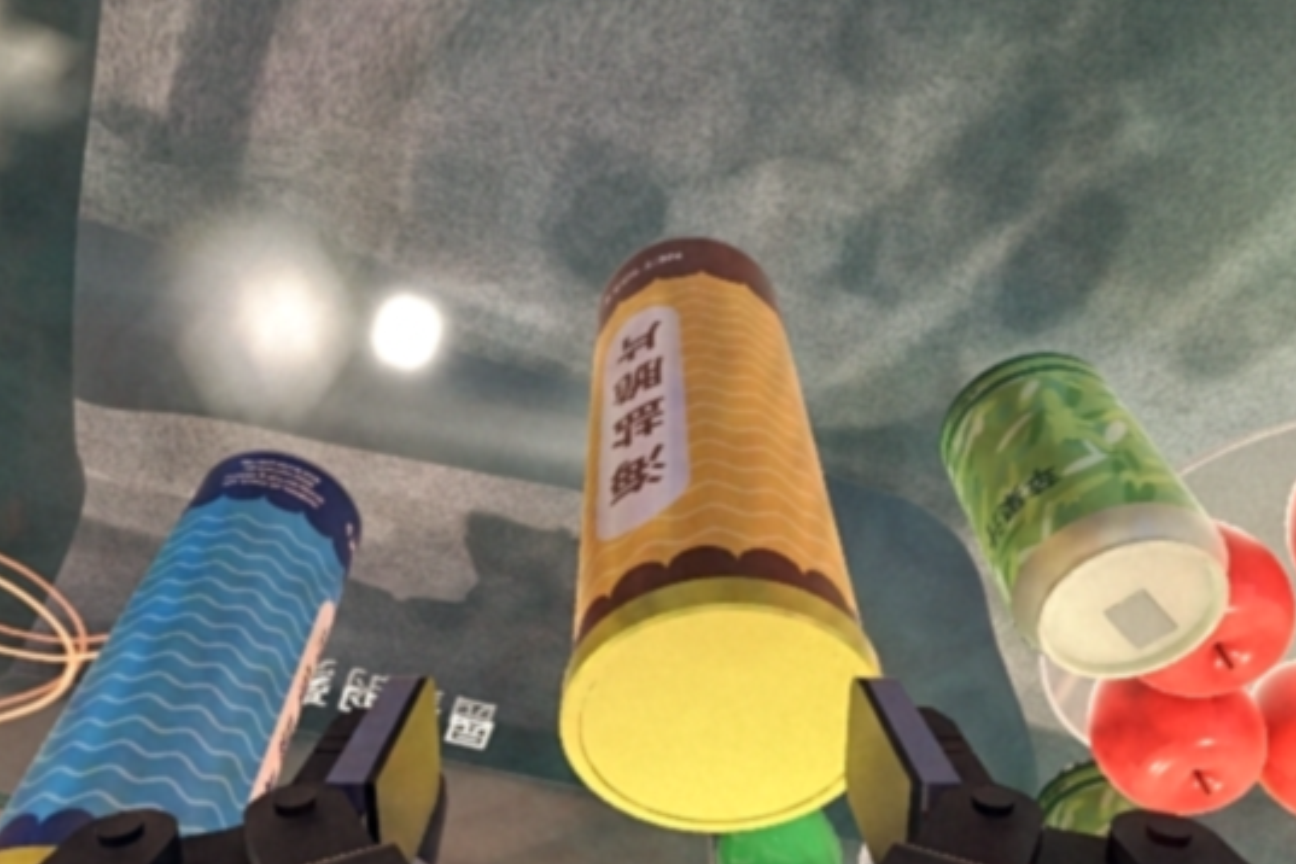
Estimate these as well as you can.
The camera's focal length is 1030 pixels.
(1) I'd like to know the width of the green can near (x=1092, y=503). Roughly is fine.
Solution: That'd be about 3 inches.
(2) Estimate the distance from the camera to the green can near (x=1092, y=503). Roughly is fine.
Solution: 12 inches.
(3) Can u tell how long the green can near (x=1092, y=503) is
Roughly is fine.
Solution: I'd put the green can near (x=1092, y=503) at 5 inches.
